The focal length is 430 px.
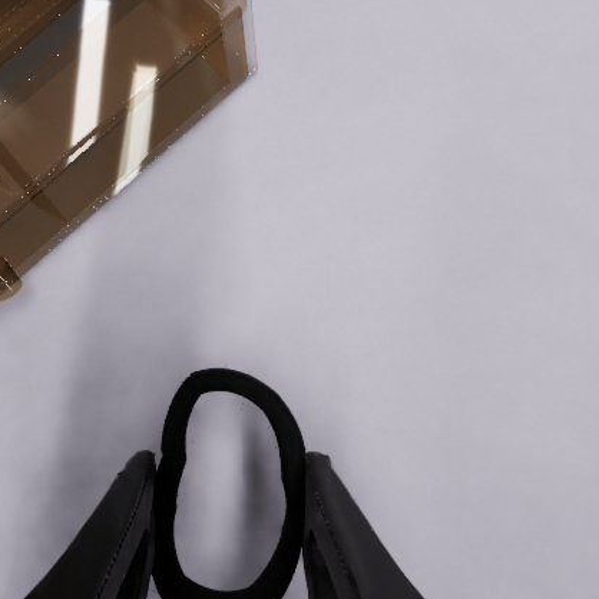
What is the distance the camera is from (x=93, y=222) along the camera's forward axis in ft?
0.439

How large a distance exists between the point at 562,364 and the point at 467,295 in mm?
32

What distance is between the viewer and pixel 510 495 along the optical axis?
0.446 feet

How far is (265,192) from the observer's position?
5.44 inches

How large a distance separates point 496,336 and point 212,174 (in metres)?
0.101

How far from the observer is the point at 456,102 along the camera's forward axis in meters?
0.144

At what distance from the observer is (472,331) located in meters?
0.139

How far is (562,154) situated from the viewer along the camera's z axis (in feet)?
0.475

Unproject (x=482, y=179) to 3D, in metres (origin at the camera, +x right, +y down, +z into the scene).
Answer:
(0.054, -0.041, 0.143)

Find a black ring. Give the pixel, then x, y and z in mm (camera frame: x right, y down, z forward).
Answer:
(169, 571), at (-29, 54, 92)

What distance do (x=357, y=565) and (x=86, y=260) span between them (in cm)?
11.5

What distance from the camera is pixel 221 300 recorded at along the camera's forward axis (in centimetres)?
13.5

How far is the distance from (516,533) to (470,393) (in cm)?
3.8

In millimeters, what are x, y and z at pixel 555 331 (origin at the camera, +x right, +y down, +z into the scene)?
(71, 6, 140)

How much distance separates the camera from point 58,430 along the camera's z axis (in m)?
0.128
